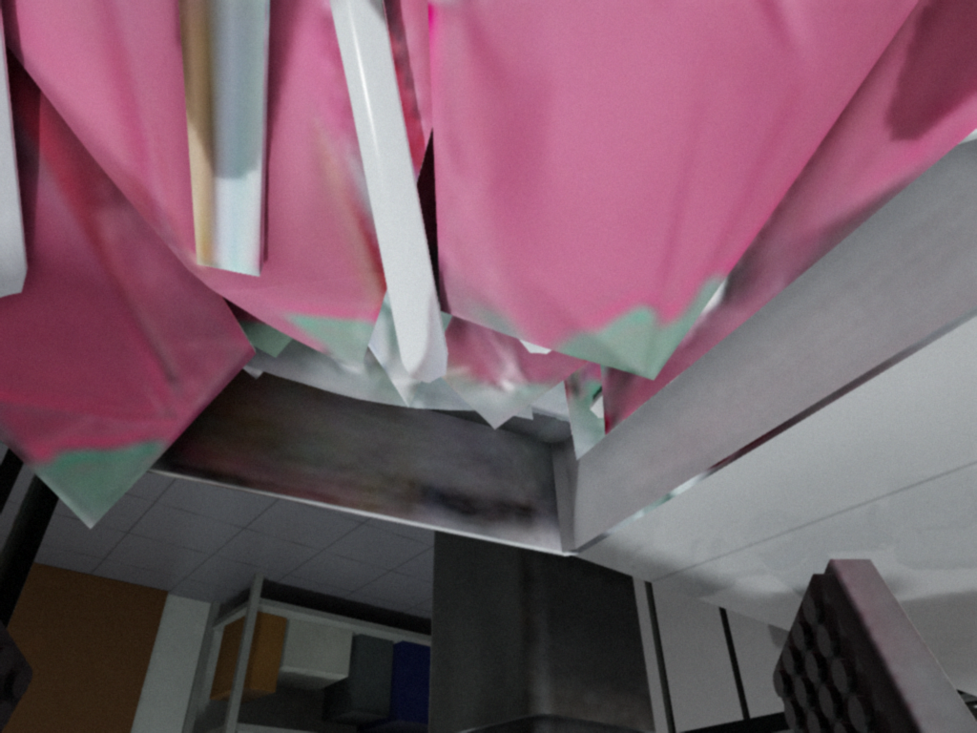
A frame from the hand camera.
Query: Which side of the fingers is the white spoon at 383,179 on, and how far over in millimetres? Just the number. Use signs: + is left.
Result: 5
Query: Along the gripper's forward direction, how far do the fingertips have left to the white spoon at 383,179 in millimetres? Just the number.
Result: 37
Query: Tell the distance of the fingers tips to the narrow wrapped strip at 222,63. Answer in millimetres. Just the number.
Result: 69
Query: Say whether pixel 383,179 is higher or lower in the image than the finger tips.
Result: higher
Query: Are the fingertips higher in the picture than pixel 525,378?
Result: no
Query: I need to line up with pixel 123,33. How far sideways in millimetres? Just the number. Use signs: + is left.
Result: 41
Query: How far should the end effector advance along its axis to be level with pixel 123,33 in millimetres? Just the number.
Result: 40
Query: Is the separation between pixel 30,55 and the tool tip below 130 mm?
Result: yes
